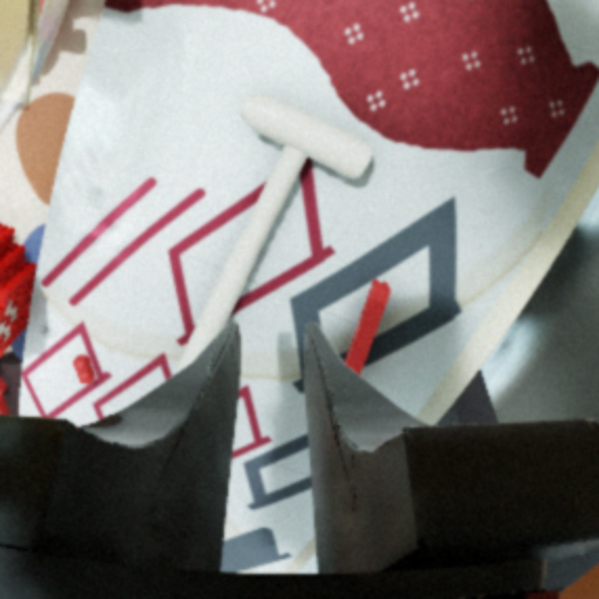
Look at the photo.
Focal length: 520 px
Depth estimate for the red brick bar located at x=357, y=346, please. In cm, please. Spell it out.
Twenty-one centimetres.
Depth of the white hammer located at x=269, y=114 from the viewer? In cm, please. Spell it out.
Sixteen centimetres.
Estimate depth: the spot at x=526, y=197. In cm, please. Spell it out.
Eighteen centimetres.
